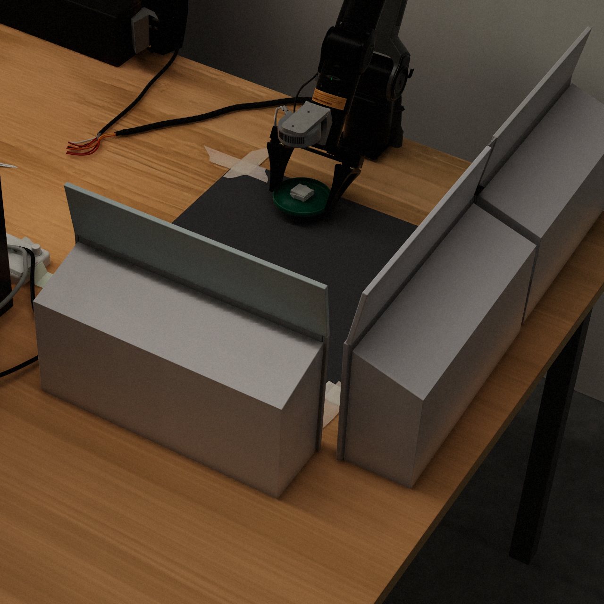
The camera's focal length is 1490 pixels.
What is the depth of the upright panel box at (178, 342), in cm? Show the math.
Actual span ≈ 36.7 cm
Edge pixels: (42, 288), (324, 401)
Apparent span = √((324 − 42)² + (401 − 288)²) = 304 px
Depth = focal length × actual span ÷ apparent span = 1490 × 36.7 ÷ 304 = 179.9 cm
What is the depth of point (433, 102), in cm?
280.0
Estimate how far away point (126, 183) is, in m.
2.235
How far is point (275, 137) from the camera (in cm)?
218.2
